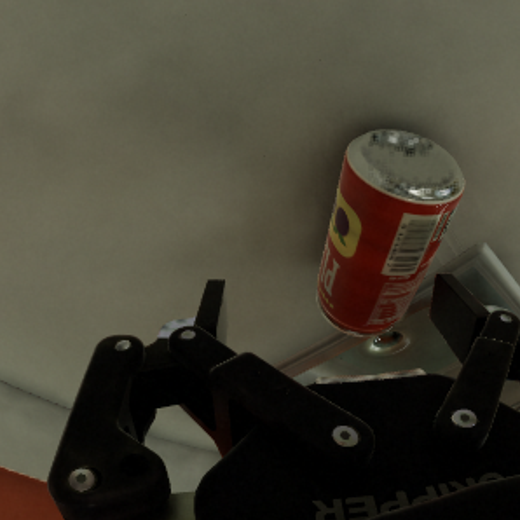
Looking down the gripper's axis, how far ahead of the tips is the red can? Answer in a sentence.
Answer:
Along the gripper's pointing direction, the red can lies ahead of the fingertips by 6 millimeters.
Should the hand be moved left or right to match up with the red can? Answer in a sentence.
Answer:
The red can lies to the gripper's right.
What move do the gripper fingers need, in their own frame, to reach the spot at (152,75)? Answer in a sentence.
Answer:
To bring the fingertips to the spot at (152,75), the gripper must move 77 millimeters left, 89 millimeters up and 29 millimeters forward.
